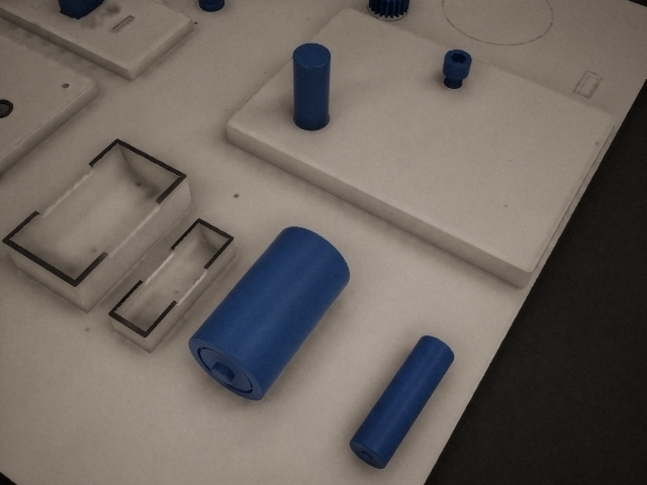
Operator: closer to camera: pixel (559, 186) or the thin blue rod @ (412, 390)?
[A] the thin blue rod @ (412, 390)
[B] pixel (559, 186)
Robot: A
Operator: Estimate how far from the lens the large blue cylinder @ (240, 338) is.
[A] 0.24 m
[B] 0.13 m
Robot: A
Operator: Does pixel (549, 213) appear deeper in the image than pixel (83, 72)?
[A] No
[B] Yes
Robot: A
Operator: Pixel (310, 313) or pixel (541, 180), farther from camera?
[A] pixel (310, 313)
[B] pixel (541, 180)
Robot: B
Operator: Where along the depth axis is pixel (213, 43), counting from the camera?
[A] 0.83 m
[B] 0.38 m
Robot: B
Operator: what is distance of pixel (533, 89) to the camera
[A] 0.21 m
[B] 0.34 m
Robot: B
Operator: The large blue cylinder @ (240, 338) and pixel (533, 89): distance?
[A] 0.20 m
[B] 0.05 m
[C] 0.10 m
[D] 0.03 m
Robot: A
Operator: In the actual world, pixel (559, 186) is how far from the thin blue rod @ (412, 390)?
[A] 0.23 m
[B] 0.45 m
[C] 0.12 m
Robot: C
